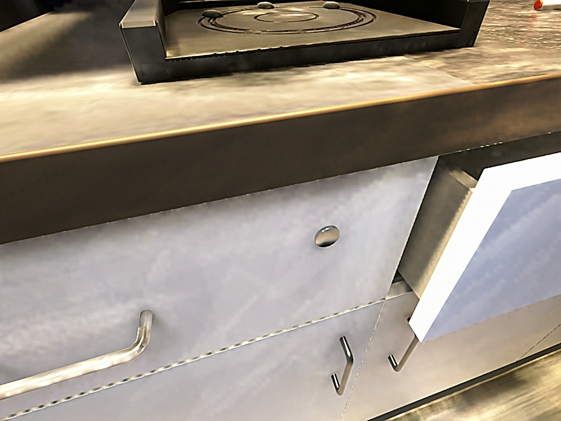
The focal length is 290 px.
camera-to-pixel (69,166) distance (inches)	4.2
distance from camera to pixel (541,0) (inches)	12.0
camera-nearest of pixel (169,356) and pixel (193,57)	pixel (193,57)
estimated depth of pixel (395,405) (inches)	24.9
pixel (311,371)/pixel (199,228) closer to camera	pixel (199,228)
